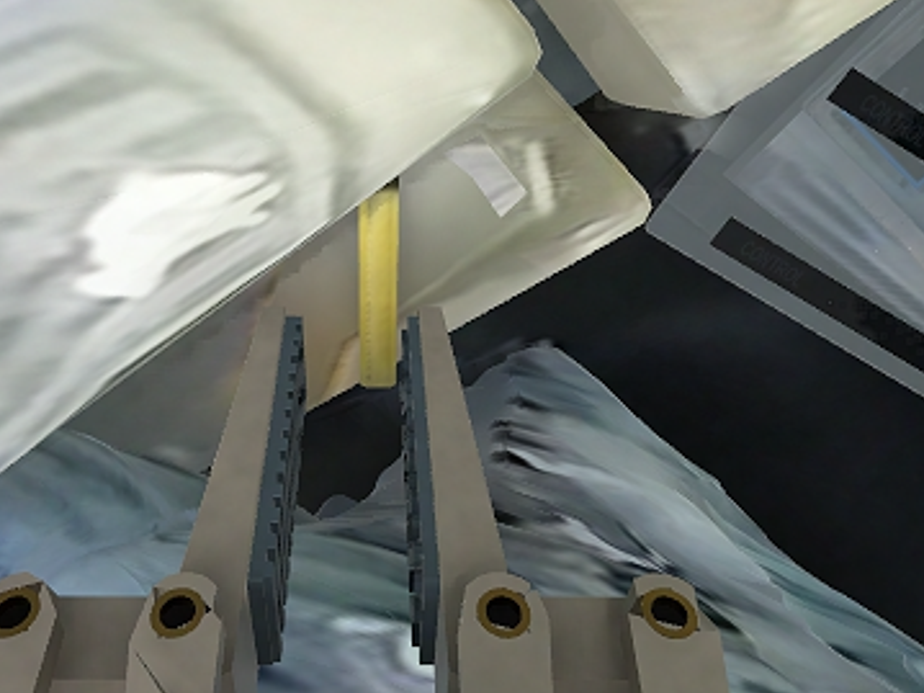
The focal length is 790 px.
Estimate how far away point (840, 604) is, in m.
0.197
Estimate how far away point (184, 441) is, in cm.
23.3
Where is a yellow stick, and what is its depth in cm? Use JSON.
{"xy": [379, 276], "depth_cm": 20.5}
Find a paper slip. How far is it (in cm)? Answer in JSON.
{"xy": [480, 155], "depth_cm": 19.9}
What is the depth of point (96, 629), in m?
0.091
